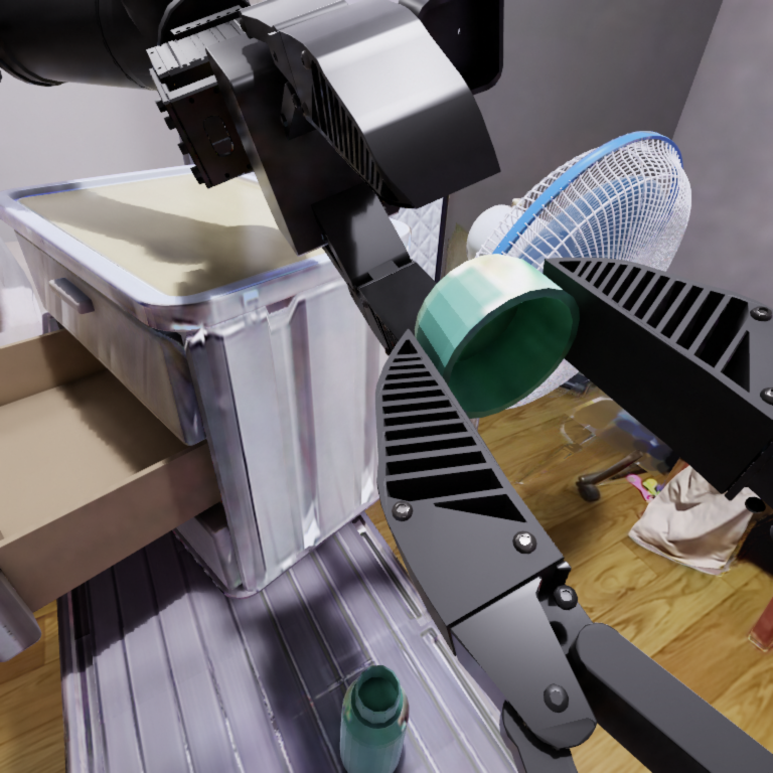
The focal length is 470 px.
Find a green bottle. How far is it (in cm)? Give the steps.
Position in the image: (383, 711)
Edge pixels: (341, 719), (408, 719)
Span in the image = 408 − 341 = 67 px
Physical span ≈ 5.2 cm
Distance = focal length × physical span ÷ span in the image = 470 × 5.2 ÷ 67 = 36.5 cm
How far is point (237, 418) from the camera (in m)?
0.389
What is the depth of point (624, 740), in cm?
7.8
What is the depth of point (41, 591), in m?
0.375
